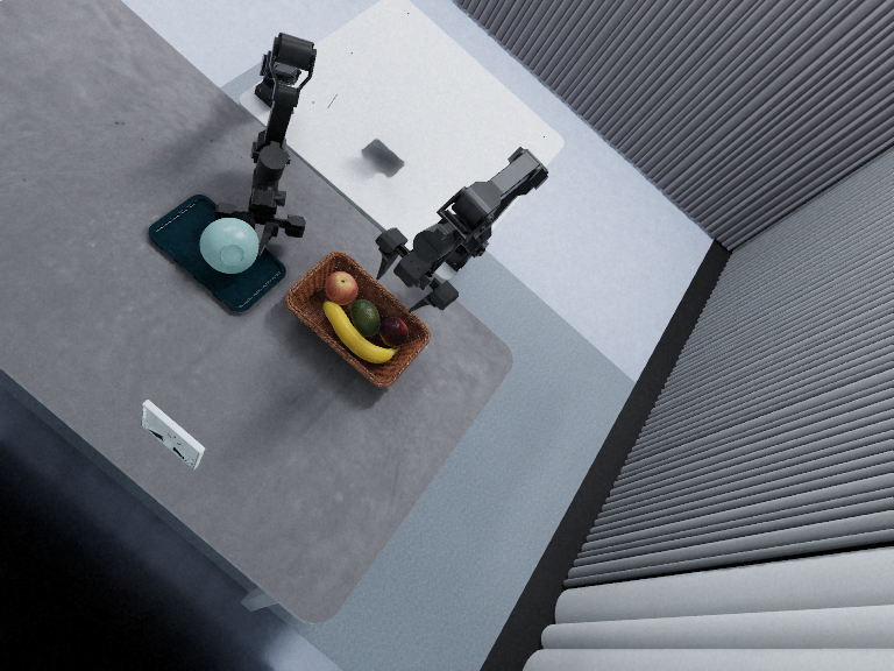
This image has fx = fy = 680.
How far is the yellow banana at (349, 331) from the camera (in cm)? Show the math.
Physical size ≈ 16.7 cm
Opposite edges: (327, 316), (389, 359)
Size in pixels = √((389 − 327)² + (359 − 316)²) = 75 px
Depth = focal length × physical size / size in pixels = 680 × 16.7 / 75 = 151.4 cm
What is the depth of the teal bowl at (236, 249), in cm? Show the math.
Physical size ≈ 11.7 cm
Opposite edges: (200, 245), (259, 245)
Size in pixels = 259 − 200 = 59 px
Depth = focal length × physical size / size in pixels = 680 × 11.7 / 59 = 134.8 cm
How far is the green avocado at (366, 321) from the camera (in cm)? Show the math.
Physical size ≈ 8.7 cm
Opposite edges: (359, 299), (371, 336)
Size in pixels = √((371 − 359)² + (336 − 299)²) = 39 px
Depth = focal length × physical size / size in pixels = 680 × 8.7 / 39 = 151.7 cm
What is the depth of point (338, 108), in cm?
177.9
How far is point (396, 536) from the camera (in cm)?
217.9
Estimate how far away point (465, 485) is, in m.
2.344
